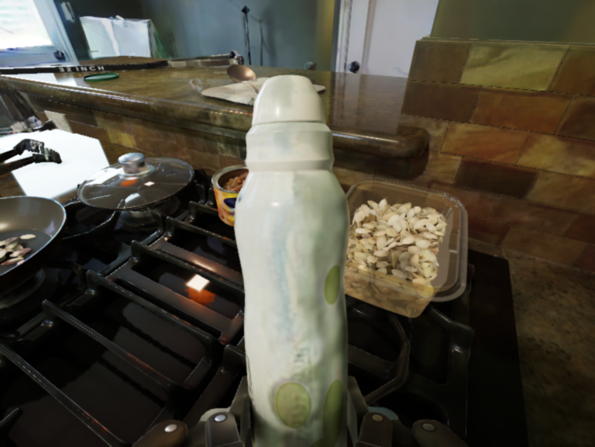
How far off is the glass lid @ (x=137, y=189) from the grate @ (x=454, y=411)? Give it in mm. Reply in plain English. Approximately 513 millimetres.
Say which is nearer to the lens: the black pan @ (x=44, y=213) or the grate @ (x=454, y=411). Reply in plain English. I'd say the grate.
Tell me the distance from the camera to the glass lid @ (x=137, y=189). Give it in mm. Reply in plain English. 471 millimetres, roughly.
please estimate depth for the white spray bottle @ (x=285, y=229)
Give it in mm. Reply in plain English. 107 millimetres.
